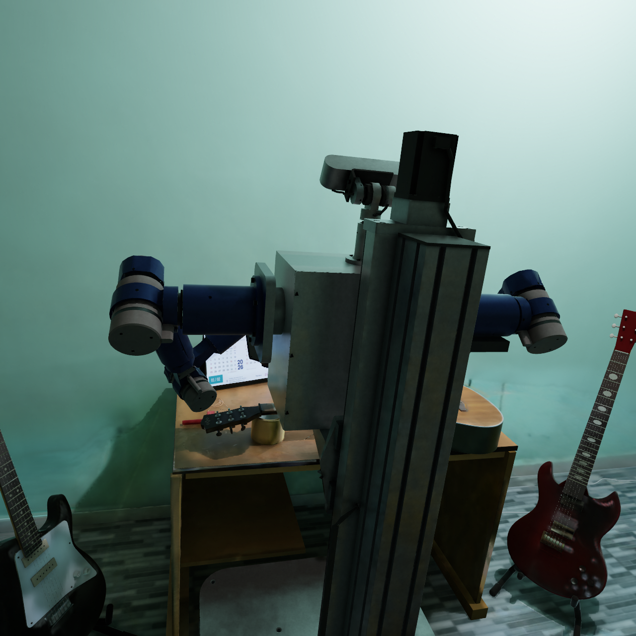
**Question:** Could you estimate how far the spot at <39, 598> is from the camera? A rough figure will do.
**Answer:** Approx. 4 feet.

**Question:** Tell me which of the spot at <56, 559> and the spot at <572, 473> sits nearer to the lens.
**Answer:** The spot at <56, 559>.

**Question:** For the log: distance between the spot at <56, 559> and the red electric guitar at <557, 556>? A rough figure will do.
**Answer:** Approx. 5 feet.

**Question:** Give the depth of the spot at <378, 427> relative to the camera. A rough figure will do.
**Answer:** Approx. 2 feet.

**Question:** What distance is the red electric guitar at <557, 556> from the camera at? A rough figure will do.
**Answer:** Approx. 5 feet.

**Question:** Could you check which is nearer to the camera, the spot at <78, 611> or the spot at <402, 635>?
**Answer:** The spot at <402, 635>.

